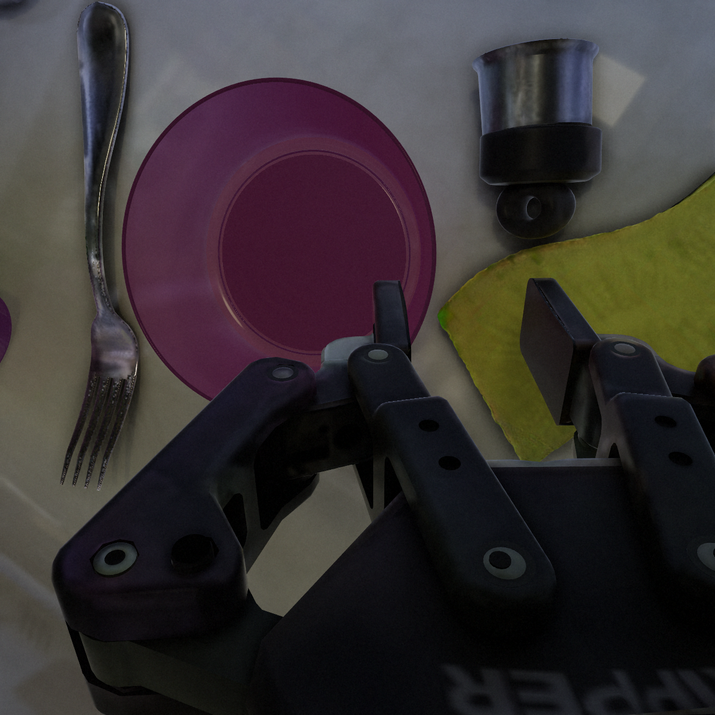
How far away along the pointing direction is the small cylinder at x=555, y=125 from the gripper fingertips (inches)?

2.5 inches

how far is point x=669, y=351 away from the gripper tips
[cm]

9.6 centimetres

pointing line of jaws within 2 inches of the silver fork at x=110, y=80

no

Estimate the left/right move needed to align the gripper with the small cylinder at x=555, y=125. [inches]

1.5 inches right

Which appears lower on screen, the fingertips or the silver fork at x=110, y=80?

the fingertips

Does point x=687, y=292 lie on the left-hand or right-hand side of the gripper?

right

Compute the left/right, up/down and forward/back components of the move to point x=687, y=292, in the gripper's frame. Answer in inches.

3.4 inches right, 0.6 inches down and 1.7 inches forward

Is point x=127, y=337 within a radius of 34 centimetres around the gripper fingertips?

yes

